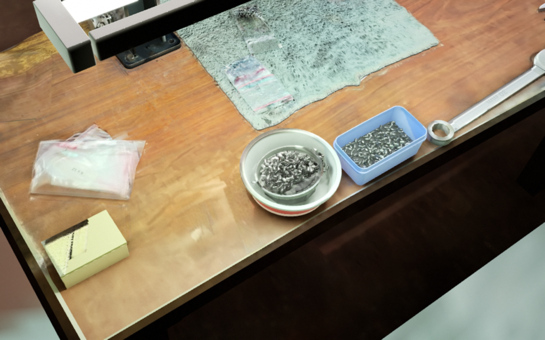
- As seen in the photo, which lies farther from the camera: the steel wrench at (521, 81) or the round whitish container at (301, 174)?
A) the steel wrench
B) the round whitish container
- A
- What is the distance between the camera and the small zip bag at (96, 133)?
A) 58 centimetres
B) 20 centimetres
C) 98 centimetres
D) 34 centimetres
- C
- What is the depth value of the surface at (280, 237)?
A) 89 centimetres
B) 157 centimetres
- A
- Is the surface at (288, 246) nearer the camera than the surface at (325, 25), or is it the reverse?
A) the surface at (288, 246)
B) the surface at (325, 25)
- A
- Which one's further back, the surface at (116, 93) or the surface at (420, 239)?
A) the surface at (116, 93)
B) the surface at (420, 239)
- B
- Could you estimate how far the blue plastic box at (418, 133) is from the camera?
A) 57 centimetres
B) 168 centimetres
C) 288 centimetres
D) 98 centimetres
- D
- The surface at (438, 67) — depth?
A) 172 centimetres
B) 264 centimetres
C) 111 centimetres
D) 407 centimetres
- C
